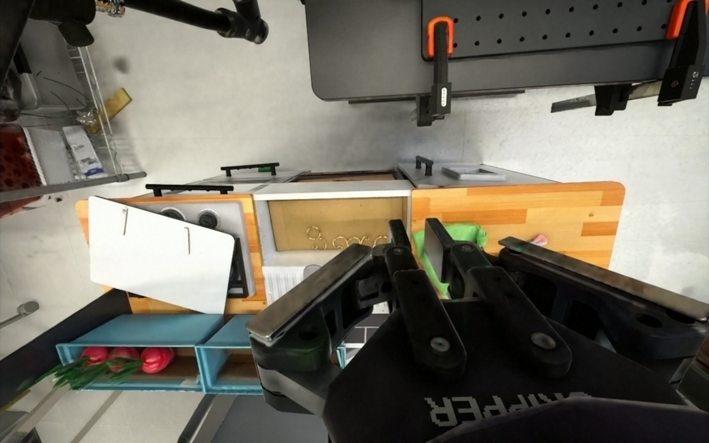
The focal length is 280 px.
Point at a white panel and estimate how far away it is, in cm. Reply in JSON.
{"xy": [157, 272], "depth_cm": 59.4}
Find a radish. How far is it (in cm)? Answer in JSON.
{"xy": [98, 368], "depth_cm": 49.0}
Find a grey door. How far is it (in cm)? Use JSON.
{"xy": [472, 176], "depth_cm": 64.5}
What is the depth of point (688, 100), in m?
0.975
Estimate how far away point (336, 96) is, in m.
0.370
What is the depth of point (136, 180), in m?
1.193
